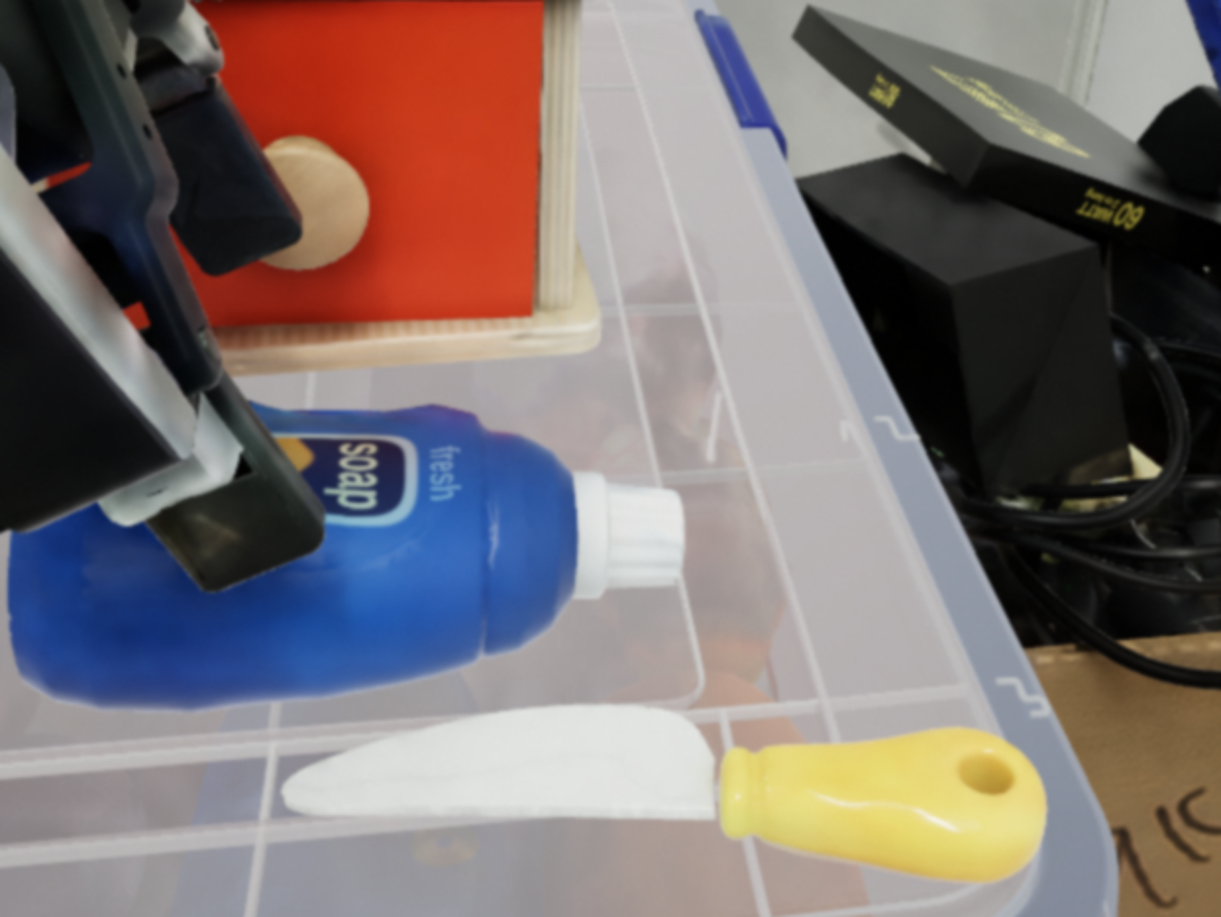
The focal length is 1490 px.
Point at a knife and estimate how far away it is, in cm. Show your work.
Location: (611, 756)
Edges: (332, 757), (714, 763)
Size in the image = sqrt((714 - 332)^2 + (763 - 757)^2) = 382 px
True size ≈ 6.9 cm
Depth = focal length * true size / size in the image = 1490 * 6.9 / 382 = 26.9 cm
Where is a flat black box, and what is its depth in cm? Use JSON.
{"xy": [1031, 132], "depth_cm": 67.6}
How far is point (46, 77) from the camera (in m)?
0.194
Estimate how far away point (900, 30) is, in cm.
148.4
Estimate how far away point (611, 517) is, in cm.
28.8
